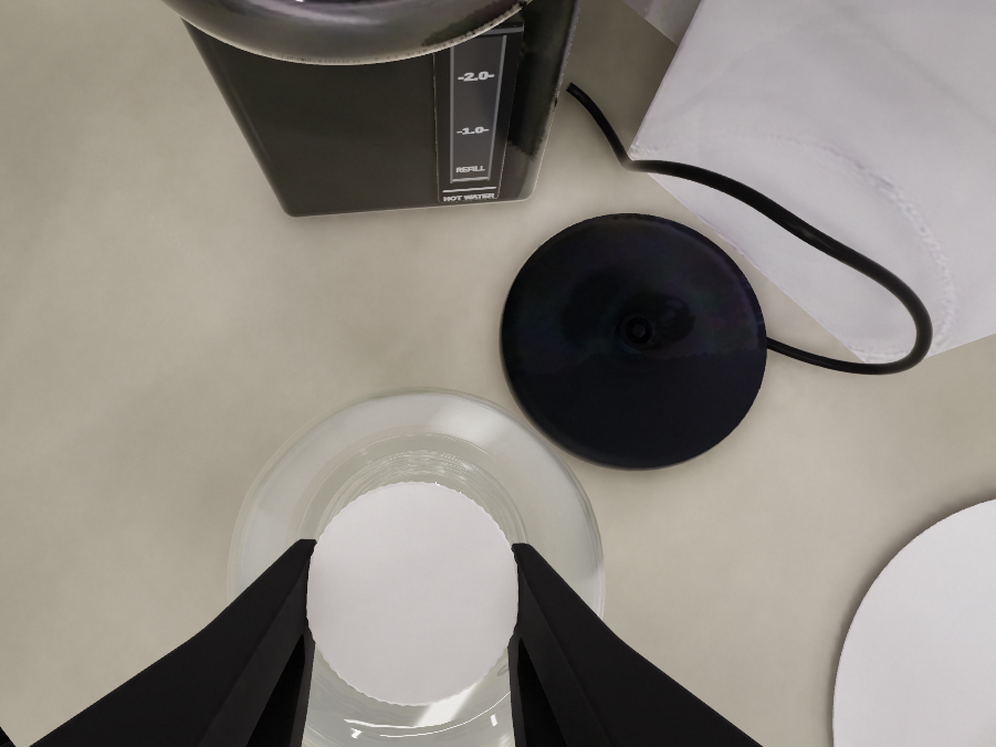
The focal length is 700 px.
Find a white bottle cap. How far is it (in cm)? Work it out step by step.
Pixel: (412, 588)
Edges: (407, 705), (418, 482)
Apparent span = √((418 − 407)² + (705 − 482)²) = 223 px
Real span ≈ 3.1 cm
Distance = focal length × real span ÷ apparent span = 700 × 3.1 ÷ 223 = 9.7 cm
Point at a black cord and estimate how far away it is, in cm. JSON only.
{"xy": [816, 239], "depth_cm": 27.6}
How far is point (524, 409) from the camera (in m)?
0.41
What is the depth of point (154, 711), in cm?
6.3
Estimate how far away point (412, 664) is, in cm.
10.0
